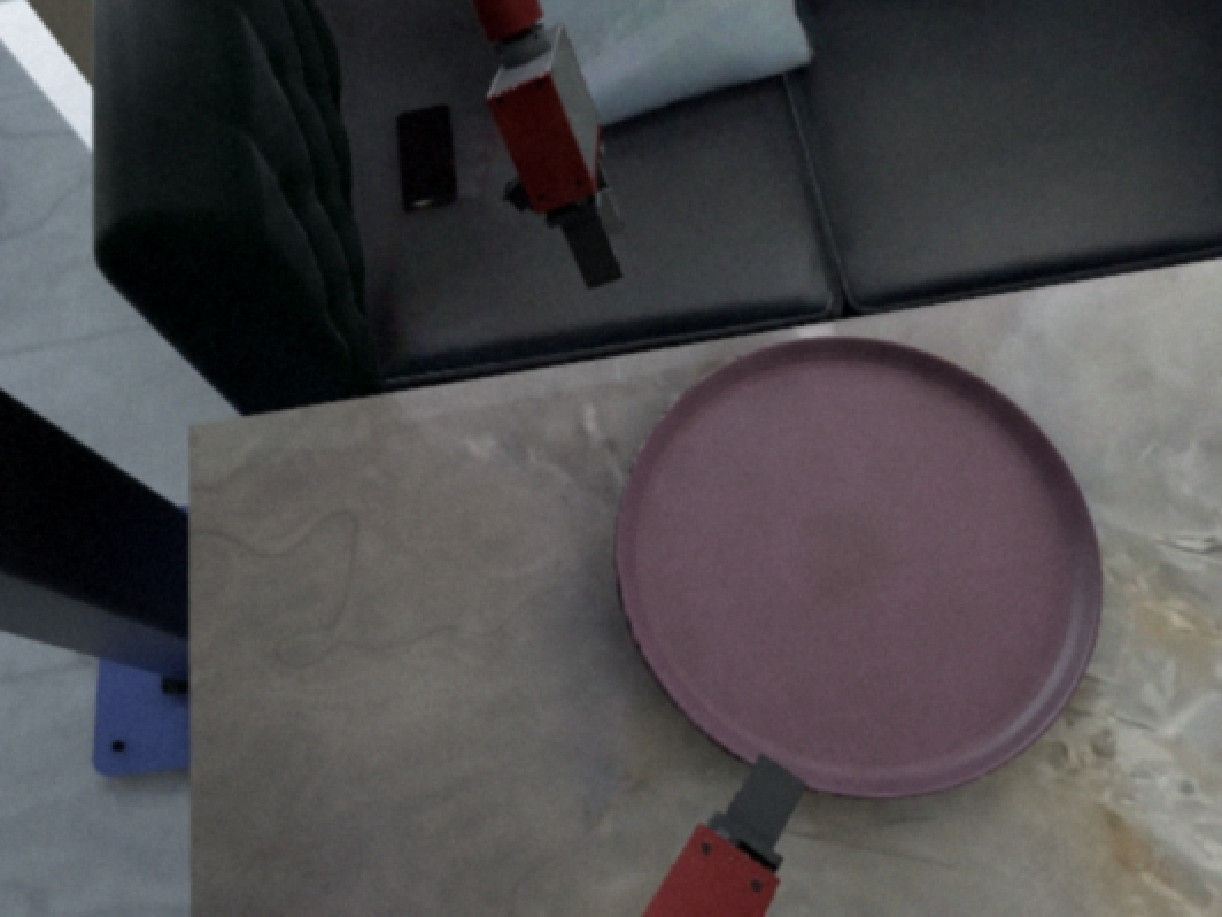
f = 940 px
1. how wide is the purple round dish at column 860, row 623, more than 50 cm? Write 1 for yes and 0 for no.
0
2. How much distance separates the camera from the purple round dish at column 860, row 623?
About 69.4 cm.
